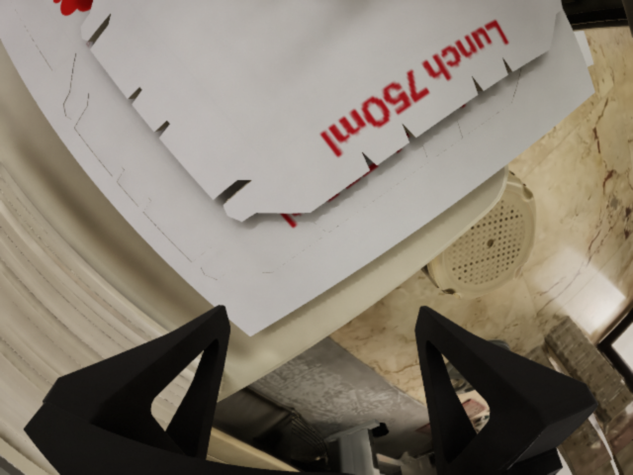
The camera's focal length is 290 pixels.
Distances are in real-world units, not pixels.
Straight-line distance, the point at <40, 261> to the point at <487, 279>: 781 mm.
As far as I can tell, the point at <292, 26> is 125 mm from the camera.
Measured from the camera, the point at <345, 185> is 165 mm away.
